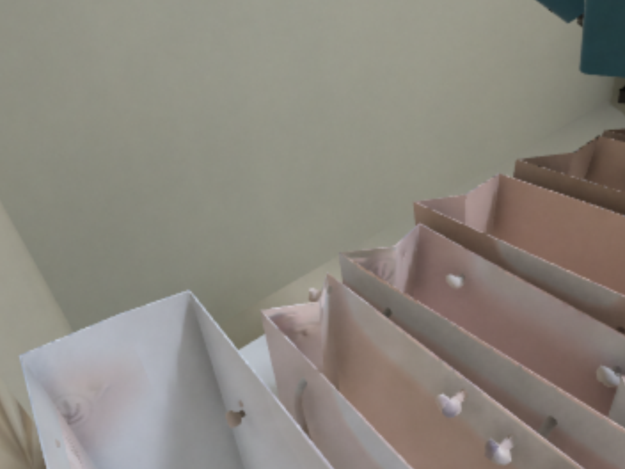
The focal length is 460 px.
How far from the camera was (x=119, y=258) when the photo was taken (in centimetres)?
111.9

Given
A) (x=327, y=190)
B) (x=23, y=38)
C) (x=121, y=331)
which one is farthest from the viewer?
(x=327, y=190)

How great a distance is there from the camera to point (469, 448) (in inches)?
5.74

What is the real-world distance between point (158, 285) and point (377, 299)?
1.14 meters

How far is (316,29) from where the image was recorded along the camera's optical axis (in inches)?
47.71

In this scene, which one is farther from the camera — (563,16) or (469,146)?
(469,146)

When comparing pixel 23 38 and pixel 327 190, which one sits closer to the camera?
pixel 23 38

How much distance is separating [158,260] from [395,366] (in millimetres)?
1121

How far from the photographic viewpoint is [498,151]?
2050 millimetres

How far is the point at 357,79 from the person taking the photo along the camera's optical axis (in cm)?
137.2

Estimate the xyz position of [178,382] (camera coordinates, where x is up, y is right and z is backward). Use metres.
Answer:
(-0.062, -0.057, -0.189)

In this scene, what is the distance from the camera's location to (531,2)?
5.765 ft

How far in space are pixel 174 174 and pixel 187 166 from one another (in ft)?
0.13

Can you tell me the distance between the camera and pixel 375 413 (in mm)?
193

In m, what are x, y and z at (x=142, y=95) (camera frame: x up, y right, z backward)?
(0.310, -0.382, -0.994)

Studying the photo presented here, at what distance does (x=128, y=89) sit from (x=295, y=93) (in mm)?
456

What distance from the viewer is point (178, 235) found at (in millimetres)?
1200

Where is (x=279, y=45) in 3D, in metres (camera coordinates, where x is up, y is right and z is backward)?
(0.481, -0.090, -1.161)

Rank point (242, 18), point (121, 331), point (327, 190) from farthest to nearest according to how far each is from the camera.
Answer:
point (327, 190), point (242, 18), point (121, 331)

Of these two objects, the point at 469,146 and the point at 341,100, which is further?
the point at 469,146

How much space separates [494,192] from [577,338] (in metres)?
0.09

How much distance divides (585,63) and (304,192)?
120.9 cm

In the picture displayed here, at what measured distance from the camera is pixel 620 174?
0.24 metres
